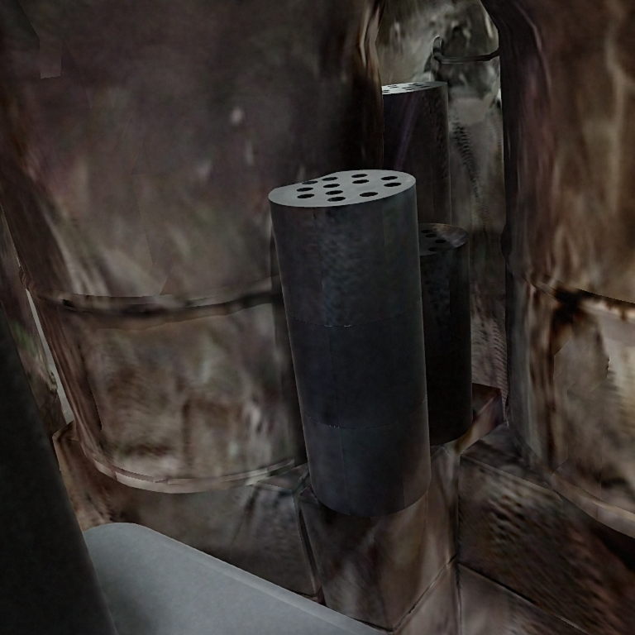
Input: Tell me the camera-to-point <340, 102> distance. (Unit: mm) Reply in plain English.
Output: It's roughly 505 mm from the lens.
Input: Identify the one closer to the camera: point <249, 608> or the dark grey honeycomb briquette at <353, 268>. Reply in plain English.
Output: The nearer one is the dark grey honeycomb briquette at <353, 268>.
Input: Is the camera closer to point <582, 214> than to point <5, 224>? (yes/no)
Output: yes
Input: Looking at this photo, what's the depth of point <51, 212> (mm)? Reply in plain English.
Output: Looks like 498 mm.
